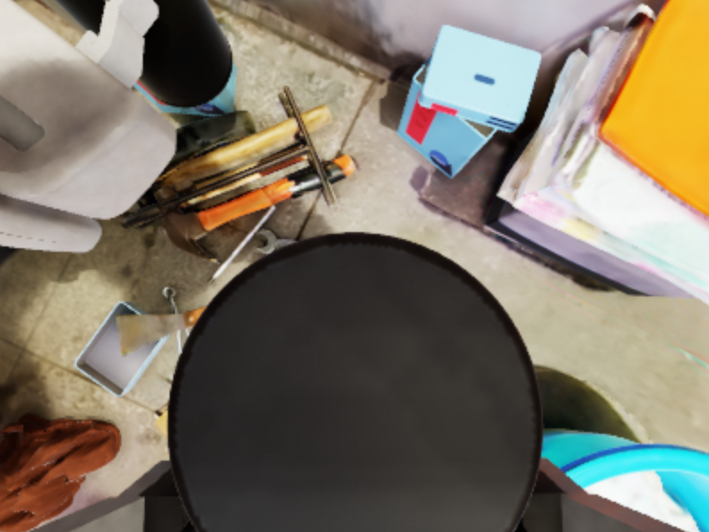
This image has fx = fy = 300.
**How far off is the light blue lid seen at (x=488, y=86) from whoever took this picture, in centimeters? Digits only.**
33.1

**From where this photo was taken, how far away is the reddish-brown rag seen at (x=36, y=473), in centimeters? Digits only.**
40.0

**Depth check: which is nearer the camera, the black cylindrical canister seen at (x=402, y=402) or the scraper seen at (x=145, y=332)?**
black cylindrical canister

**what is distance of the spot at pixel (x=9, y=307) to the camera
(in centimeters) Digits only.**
45.0

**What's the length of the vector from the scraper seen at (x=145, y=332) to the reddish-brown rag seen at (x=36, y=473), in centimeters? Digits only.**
24.1

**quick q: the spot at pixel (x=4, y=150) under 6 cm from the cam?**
no

